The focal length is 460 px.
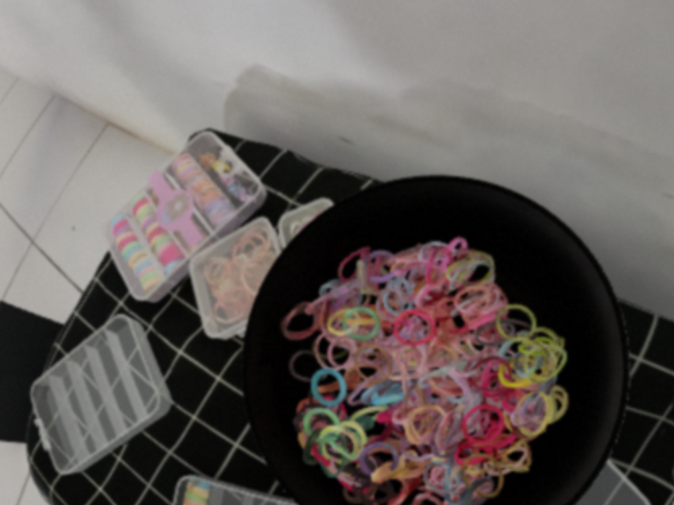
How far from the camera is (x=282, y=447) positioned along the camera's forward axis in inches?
8.64

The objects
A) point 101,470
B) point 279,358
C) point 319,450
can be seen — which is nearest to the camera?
point 319,450

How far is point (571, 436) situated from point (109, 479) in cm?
31.5

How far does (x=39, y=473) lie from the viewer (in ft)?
0.98

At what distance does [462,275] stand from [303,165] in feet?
0.48

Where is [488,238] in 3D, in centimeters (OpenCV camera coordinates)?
(8.2, -0.7, 24.2)

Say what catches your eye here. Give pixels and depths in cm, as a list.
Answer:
- clear compartment box [78,389]: 30.4 cm
- filled compartment box [214,206]: 31.5 cm

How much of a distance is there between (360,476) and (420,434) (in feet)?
0.13

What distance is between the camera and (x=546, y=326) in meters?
0.23

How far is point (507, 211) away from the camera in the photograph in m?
0.22

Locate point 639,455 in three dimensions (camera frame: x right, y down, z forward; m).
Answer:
(0.171, 0.121, 0.210)

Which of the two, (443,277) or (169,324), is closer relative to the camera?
(443,277)

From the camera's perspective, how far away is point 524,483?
19.8cm

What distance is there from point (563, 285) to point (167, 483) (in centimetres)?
28.3

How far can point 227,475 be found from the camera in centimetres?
28.0

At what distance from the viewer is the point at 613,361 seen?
0.18 meters

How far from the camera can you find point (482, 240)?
24.5cm

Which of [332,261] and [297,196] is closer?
[332,261]
